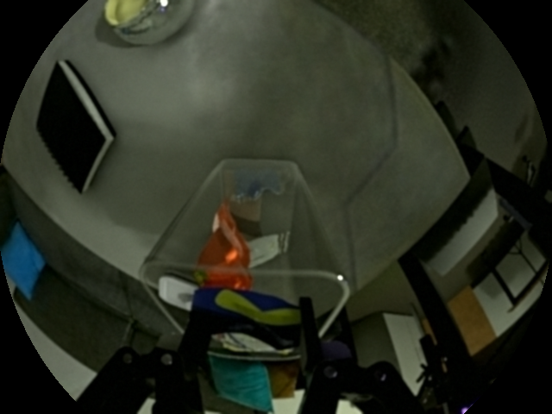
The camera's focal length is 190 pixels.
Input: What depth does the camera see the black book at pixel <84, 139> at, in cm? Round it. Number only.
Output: 15
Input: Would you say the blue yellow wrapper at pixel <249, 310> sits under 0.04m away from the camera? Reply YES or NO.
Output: NO
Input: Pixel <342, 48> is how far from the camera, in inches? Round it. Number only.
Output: 5
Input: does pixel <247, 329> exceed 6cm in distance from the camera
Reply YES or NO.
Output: YES
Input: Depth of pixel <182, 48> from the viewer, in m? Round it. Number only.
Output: 0.13
